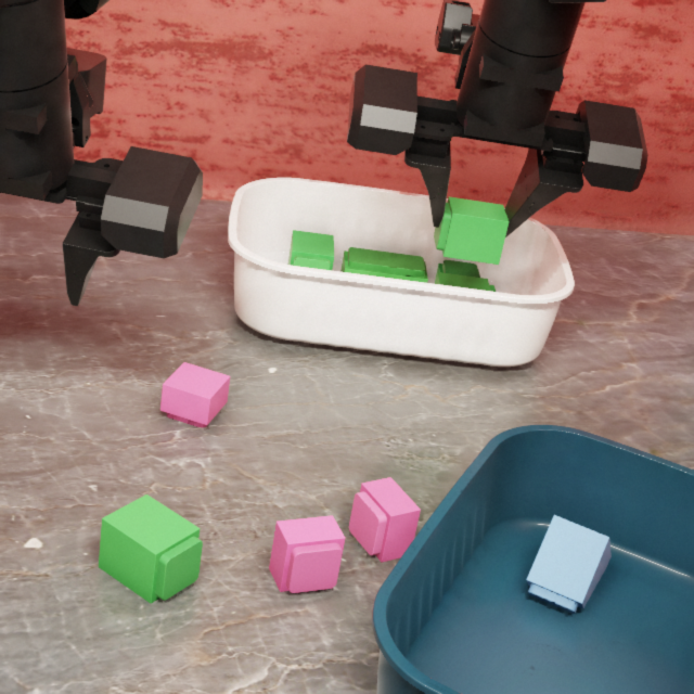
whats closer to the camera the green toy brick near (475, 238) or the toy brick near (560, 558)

The toy brick

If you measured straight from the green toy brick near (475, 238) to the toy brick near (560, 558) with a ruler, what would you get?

Around 10.1 inches

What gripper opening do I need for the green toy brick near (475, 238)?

Around 1.7 inches

